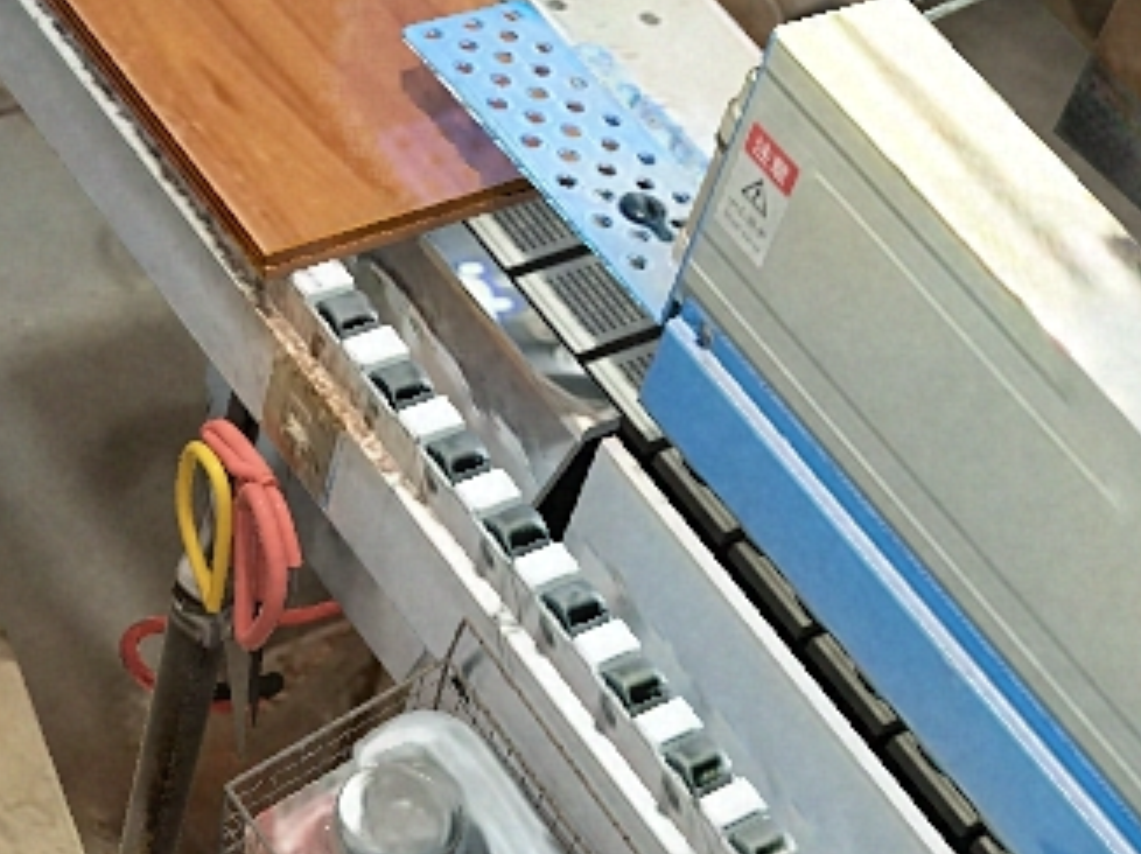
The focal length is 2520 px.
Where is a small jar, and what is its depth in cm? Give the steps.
Pixel: (379, 852)
Opposite edges: (329, 829), (462, 829)
Size in the image = 462 - 329 = 133 px
True size: about 6.2 cm
Depth = focal length * true size / size in the image = 2520 * 6.2 / 133 = 117.5 cm
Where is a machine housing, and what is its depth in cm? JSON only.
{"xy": [663, 173], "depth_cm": 127.4}
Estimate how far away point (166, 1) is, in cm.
131.0
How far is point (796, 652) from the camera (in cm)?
122.5
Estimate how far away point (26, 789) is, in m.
1.784
